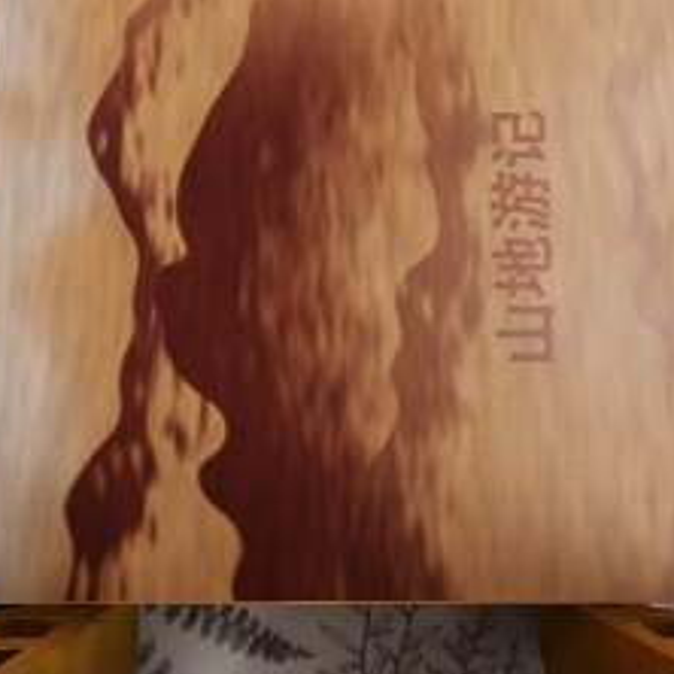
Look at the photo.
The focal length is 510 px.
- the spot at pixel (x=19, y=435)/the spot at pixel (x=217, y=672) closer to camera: the spot at pixel (x=19, y=435)
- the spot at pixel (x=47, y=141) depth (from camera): 3.2 in
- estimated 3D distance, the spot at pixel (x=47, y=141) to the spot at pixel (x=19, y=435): 2.0 in
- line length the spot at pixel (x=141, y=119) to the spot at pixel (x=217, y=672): 4.2 in
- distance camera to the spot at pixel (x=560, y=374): 3.9 in
